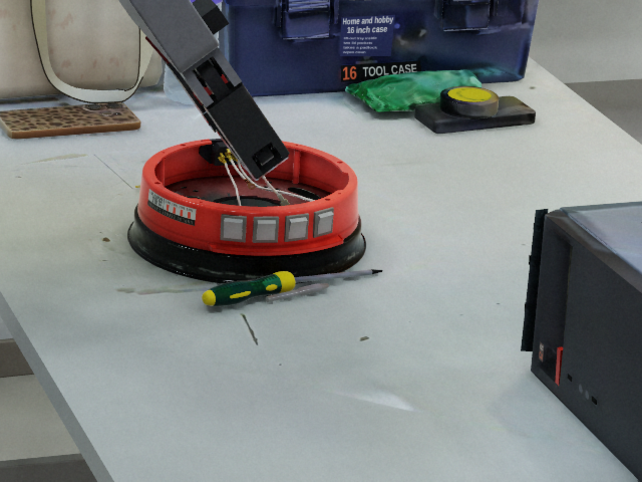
> How much distance separates the camera from the leopard print phone seen at [41, 127] (metres)? Leave out the unit.
3.14
> How much distance separates the camera from the green plastic bag seen at [399, 91] (metres)? Leave out the unit.
3.28
> How much distance separates the camera from point [491, 125] (metres)? Leave out the unit.
3.25
> How much distance separates the camera from the black rectangular block seen at [513, 108] (metres)? Leave out the unit.
3.28
> How much distance separates the camera from the yellow-topped tape roll seen at [470, 98] (metres)? Leave out the unit.
3.25
